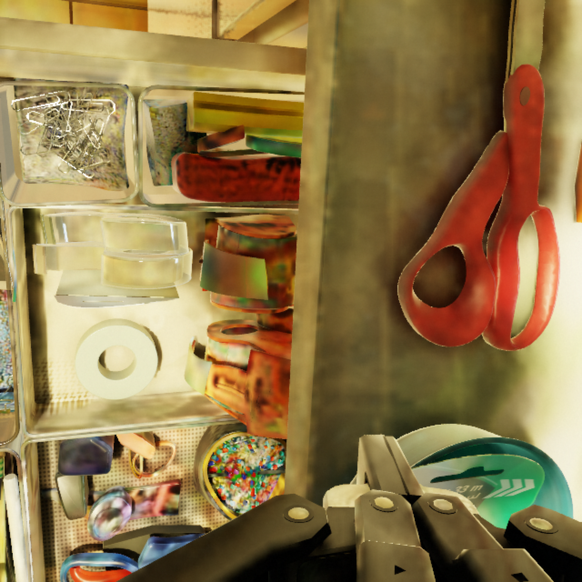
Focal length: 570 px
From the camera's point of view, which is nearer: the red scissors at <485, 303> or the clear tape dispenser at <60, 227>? red scissors
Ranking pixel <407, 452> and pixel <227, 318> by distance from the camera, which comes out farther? pixel <227, 318>
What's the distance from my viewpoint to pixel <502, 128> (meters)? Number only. 0.250
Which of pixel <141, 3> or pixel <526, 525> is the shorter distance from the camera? pixel <526, 525>
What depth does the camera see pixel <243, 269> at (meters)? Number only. 0.370
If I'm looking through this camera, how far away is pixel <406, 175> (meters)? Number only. 0.241
